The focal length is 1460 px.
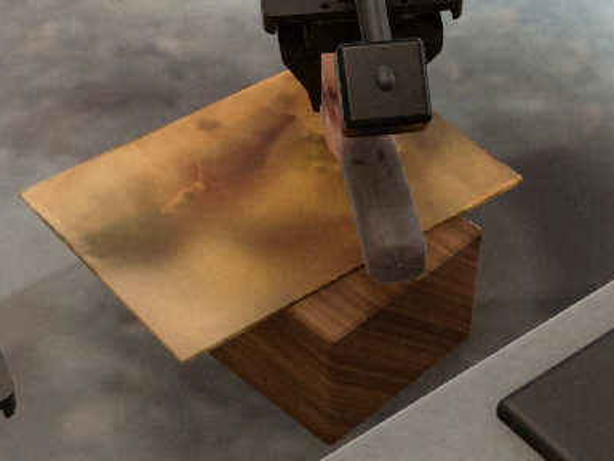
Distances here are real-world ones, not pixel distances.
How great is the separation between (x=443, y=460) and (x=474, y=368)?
0.061 meters

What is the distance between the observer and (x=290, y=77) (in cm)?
86.9

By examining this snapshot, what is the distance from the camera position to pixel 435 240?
0.770m

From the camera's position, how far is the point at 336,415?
2.489 feet

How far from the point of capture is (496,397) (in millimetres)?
544

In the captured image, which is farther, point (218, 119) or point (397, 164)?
point (218, 119)

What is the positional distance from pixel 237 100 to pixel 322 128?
56 mm

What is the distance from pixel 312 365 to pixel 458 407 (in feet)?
0.679

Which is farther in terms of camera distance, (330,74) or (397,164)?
(330,74)

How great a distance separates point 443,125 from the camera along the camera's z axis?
83.7cm

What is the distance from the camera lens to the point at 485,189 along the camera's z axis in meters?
0.796

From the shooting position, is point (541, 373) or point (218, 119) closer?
point (541, 373)

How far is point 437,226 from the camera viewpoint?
777 mm

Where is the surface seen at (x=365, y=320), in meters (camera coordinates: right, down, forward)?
(0.029, 0.045, 0.730)

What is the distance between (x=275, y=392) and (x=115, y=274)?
111 millimetres

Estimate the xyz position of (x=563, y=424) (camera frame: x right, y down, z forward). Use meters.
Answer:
(0.092, 0.070, 0.524)

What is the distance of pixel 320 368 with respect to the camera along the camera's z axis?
73.8cm
